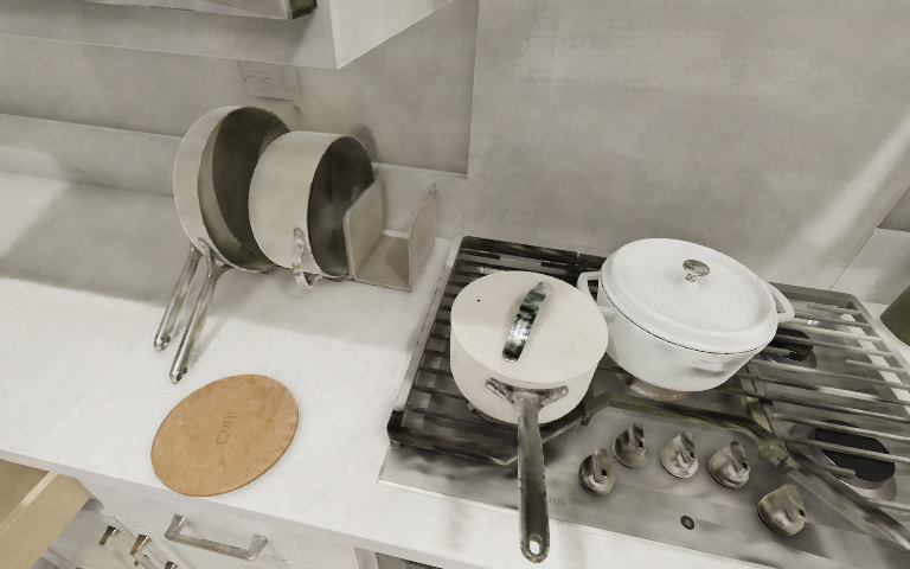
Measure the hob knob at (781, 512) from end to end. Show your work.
Real size ≈ 5.2 cm
Edge pixels: (763, 522), (802, 503)
Size in the image = √((802 − 763)² + (522 − 503)²) = 43 px
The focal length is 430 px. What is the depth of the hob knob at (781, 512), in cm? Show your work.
Depth = focal length × real size ÷ size in the image = 430 × 5.2 ÷ 43 = 52.0 cm
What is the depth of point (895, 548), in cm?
52.2
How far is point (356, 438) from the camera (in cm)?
60.6
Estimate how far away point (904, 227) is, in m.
0.81
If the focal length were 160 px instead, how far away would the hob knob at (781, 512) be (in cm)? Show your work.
Depth = focal length × real size ÷ size in the image = 160 × 5.2 ÷ 43 = 19.3 cm
